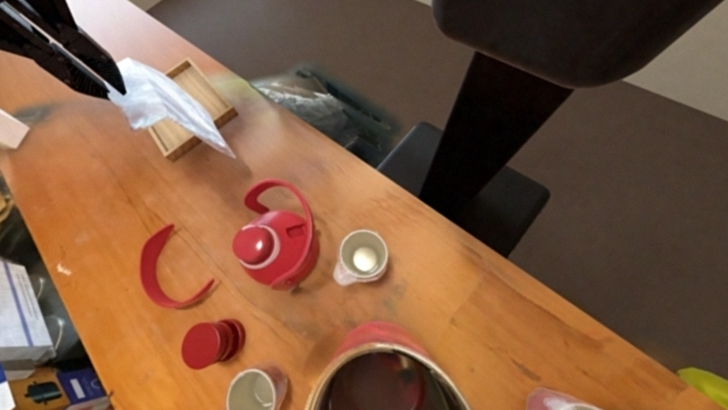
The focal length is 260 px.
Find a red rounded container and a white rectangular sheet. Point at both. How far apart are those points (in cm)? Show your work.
Red rounded container: pixel (299, 253), depth ≈ 39.6 cm
White rectangular sheet: pixel (146, 99), depth ≈ 32.8 cm
Difference in the image plane ≈ 28.4 cm
Depth difference = 39.6 − 32.8 = 6.8 cm
Total distance = √(difference in the image plane² + depth difference²) = √(28.4² + 6.8²) = 29.2 cm
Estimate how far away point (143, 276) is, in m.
0.451
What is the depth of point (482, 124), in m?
0.492
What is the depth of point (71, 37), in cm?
27.2
